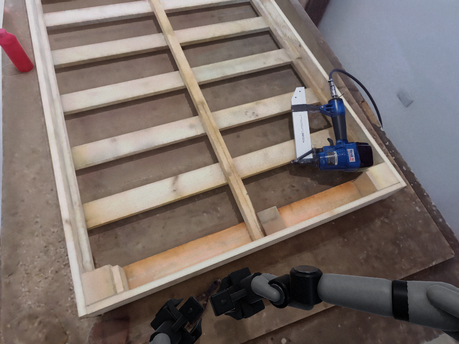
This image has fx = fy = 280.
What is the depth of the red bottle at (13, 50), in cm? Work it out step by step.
Actual span ≈ 6.4 cm
Edges: (7, 55), (21, 45)
Apparent span = √((21 − 7)² + (55 − 45)²) = 17 px
Distance from the camera = focal length × actual span / apparent span = 280 × 6.4 / 17 = 105.4 cm
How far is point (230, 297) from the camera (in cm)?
60.6
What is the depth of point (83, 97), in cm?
107.6
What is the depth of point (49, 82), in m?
1.05
